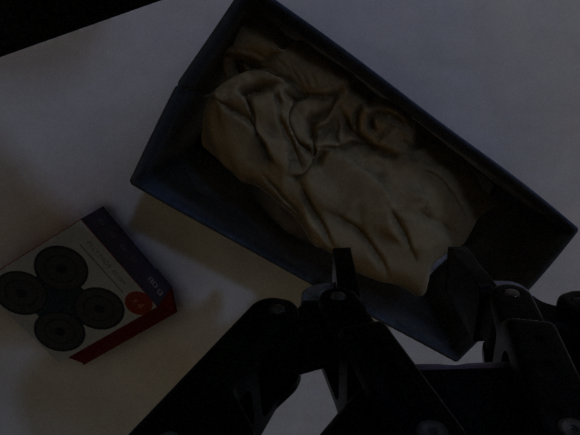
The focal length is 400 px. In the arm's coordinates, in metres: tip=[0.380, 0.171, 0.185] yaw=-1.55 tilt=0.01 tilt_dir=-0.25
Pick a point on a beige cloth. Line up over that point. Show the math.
Beige cloth: at (408, 190)
Where the gripper would land: (368, 199)
Error right in the image ~ 0.029 m
Error up in the image ~ 0.003 m
Image right, in the arm's axes = (cos(yaw), sin(yaw)) = (cos(-1.55), sin(-1.55)) = (0.021, -1.000)
Image up, in the arm's axes = (-sin(yaw), cos(yaw)) = (1.000, 0.021)
Move = error right * image right + error up * image up = 0.029 * (0.021, -1.000) + 0.003 * (1.000, 0.021) = (0.004, -0.029) m
Target = tip + move = (0.380, 0.171) + (0.004, -0.029) = (0.384, 0.142) m
Distance to move = sqrt(0.004**2 + (-0.029)**2) = 0.029 m
Already lined up (within 0.02 m)? 0.029 >= 0.02, so no
